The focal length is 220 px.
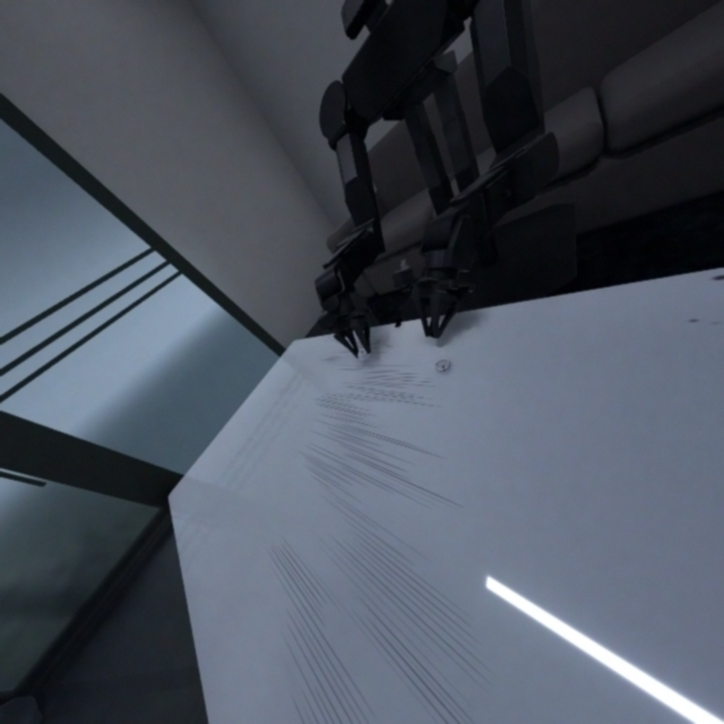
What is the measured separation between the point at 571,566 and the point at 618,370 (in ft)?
0.701

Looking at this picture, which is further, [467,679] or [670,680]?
[467,679]

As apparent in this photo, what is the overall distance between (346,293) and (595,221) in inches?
49.88

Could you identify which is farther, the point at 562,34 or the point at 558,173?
the point at 562,34

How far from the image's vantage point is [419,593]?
0.224 m

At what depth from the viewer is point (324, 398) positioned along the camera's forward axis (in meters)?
0.555

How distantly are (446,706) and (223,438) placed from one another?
79.3 cm

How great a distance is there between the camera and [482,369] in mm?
352

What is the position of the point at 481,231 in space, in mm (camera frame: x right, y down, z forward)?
(208, -228, 377)

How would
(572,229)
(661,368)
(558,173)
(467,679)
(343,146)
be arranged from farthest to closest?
(558,173) → (572,229) → (343,146) → (661,368) → (467,679)

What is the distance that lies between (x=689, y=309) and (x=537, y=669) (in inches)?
15.46

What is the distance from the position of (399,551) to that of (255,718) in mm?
227

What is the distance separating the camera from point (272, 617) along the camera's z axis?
0.288m

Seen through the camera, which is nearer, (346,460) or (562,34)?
(346,460)

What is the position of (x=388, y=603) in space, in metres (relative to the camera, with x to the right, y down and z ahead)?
(0.029, 0.260, 0.232)

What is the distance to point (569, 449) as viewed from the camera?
23.0 cm

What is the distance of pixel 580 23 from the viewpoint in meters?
0.983

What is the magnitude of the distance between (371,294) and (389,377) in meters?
1.602

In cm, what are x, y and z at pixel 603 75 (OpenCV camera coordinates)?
(117.9, -139.9, 105.2)

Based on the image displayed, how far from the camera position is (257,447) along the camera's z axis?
0.585 meters

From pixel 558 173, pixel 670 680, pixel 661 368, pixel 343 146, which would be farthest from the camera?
pixel 558 173

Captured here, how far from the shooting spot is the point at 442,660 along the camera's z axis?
18.8cm

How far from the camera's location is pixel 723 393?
0.645 ft
